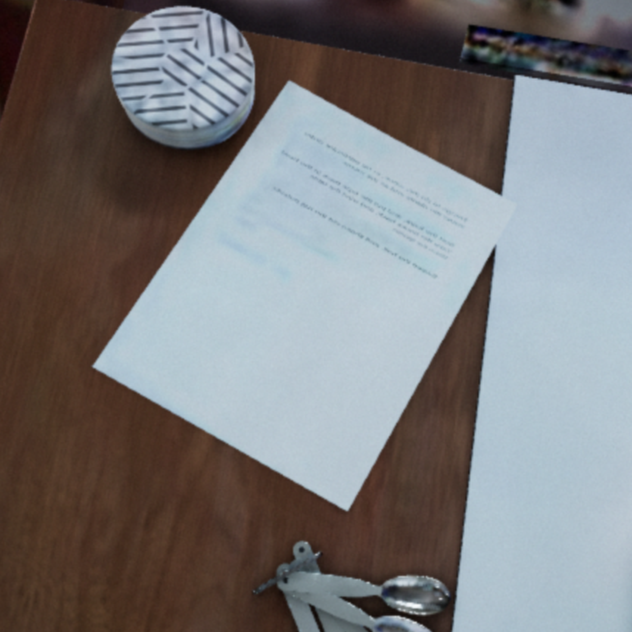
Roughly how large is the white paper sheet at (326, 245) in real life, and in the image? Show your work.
Actual size ≈ 27.6 cm
Edge pixels: (220, 438), (388, 135)
Apparent size = √((388 - 220)² + (438 - 135)²) = 346 px
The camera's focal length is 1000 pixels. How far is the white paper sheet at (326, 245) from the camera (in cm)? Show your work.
Depth = focal length · actual size / apparent size = 1000 · 27.6 / 346 = 79.8 cm
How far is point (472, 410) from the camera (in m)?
0.762
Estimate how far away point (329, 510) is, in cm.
72.6
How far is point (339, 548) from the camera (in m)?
0.719
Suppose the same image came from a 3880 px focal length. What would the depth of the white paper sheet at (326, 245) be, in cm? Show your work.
Depth = focal length · actual size / apparent size = 3880 · 27.6 / 346 = 309.5 cm
